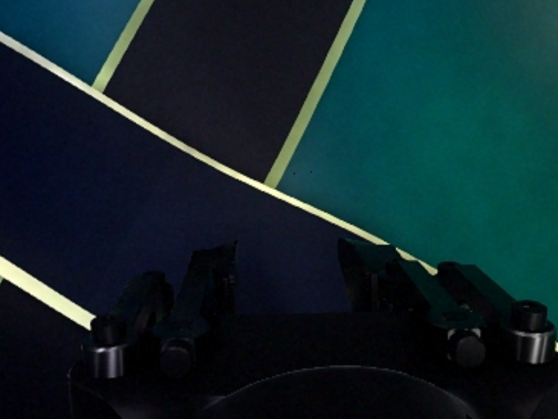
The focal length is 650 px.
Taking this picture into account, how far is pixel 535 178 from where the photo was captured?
277 millimetres

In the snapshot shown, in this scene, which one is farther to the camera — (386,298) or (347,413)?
(386,298)

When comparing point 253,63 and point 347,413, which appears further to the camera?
point 253,63

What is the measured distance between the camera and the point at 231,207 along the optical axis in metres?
0.270

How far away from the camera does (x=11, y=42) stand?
275 mm

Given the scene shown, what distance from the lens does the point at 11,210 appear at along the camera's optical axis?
0.270 metres

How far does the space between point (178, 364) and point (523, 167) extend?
20.8 centimetres

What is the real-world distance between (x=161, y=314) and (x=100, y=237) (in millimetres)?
122

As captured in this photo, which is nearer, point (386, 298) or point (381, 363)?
point (381, 363)

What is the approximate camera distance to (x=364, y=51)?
0.279 meters

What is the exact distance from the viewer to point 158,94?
0.903ft

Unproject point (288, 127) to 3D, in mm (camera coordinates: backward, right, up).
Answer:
(-275, 4, 35)

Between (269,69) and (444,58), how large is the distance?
0.075 metres

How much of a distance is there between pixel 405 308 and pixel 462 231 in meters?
0.136

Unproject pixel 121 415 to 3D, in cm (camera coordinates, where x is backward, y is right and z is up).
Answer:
(-10.8, -2.6, -3.4)

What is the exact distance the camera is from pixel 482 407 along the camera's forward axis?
0.351 feet

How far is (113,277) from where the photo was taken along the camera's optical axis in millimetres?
268

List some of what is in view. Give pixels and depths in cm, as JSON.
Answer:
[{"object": "black strip", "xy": [256, 14], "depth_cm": 27.6}]
